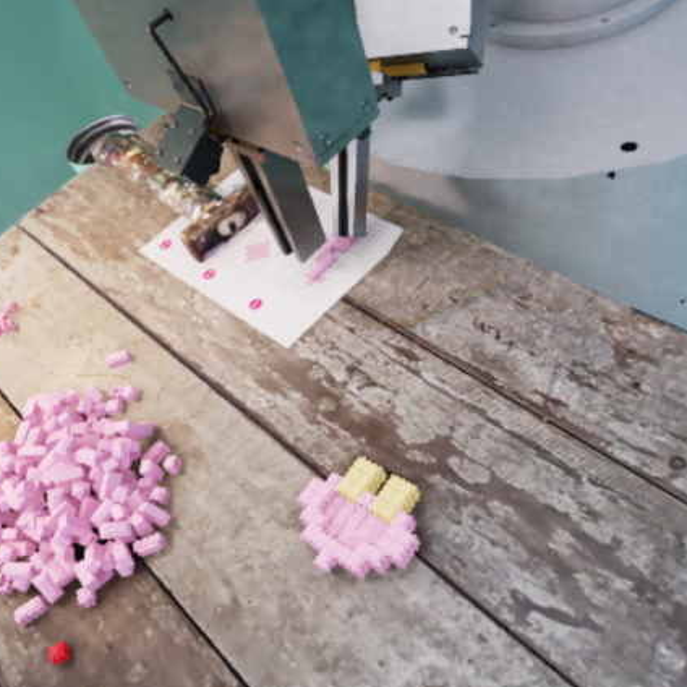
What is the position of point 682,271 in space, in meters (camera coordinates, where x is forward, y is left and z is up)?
(0.536, -0.266, 0.056)

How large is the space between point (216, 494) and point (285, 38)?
231 millimetres

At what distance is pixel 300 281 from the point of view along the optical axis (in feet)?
1.524

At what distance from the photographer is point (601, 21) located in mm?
555

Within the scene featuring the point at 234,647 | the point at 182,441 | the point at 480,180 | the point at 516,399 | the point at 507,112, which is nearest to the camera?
the point at 234,647

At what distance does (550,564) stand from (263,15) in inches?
10.11

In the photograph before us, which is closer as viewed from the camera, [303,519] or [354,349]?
[303,519]

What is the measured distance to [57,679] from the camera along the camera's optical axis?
33.5 centimetres

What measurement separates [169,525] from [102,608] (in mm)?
52

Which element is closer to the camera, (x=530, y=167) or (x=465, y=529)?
(x=465, y=529)

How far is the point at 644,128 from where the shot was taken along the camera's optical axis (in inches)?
18.84

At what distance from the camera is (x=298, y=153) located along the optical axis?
319 mm

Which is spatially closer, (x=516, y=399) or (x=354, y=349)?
(x=516, y=399)

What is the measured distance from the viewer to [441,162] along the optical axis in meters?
0.516

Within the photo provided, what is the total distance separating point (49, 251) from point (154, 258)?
125mm

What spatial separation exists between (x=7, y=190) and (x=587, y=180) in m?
0.954

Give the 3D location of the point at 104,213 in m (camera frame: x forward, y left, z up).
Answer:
(0.585, 0.198, 0.107)

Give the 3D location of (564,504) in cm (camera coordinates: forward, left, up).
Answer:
(31.9, -10.5, -7.7)

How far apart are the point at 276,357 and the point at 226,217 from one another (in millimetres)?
128

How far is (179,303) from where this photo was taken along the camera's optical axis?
48.7 cm

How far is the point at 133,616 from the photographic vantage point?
0.345 metres

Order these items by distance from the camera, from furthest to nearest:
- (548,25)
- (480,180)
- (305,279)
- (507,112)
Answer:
(548,25) > (507,112) > (480,180) > (305,279)

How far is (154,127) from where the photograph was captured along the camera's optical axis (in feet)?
2.137
